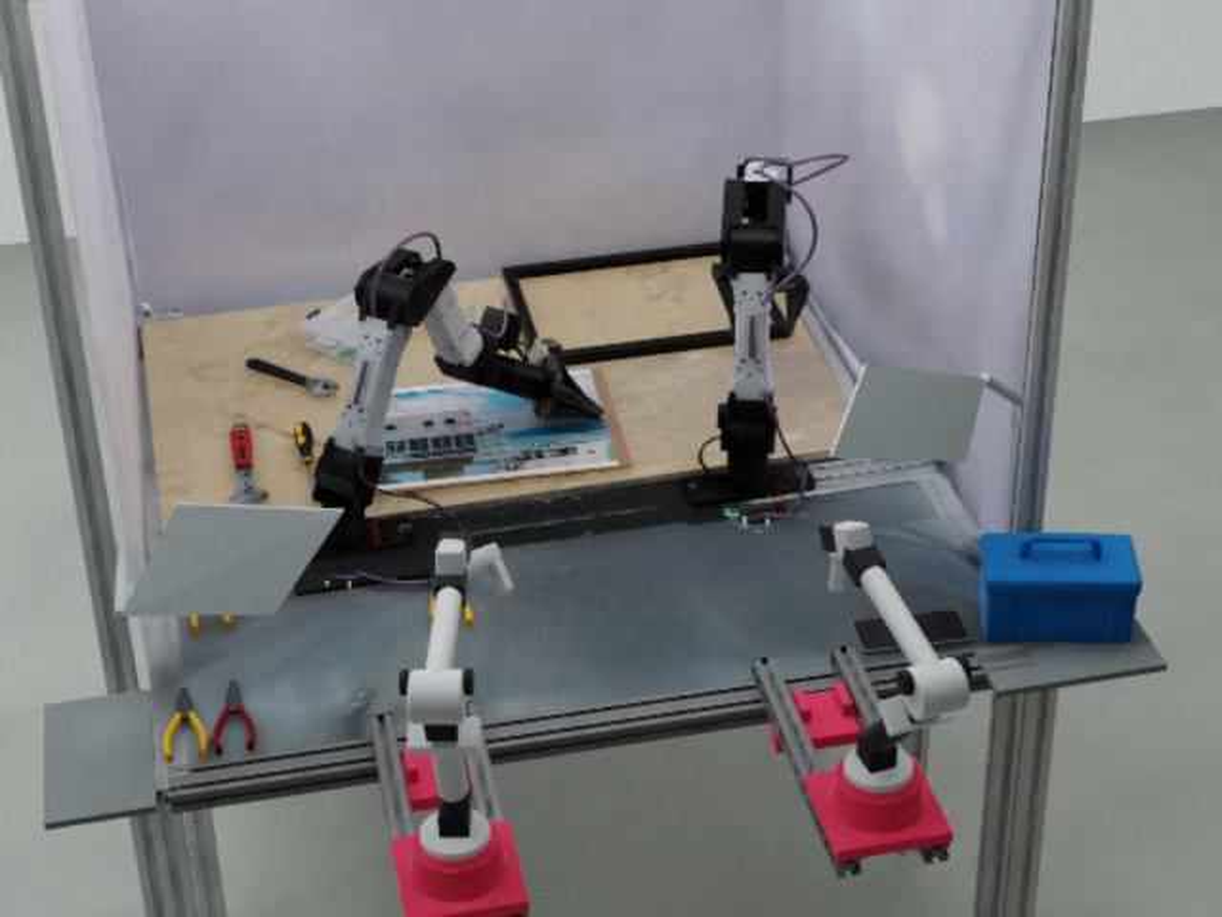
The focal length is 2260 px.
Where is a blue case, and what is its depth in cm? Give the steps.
Location: (1091, 598)
Endpoints: (979, 588), (1141, 588)
Size in pixels = 1141 − 979 = 162 px
True size ≈ 21.5 cm
Depth = focal length × true size ÷ size in pixels = 2260 × 21.5 ÷ 162 = 299.9 cm
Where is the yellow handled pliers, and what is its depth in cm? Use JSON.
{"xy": [184, 698], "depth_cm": 301.3}
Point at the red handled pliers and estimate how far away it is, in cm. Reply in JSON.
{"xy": [231, 696], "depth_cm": 301.2}
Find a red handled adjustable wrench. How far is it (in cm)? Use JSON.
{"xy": [241, 495], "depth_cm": 342.0}
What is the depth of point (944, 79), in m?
3.22
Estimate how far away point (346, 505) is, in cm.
326.4
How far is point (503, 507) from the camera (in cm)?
343.3
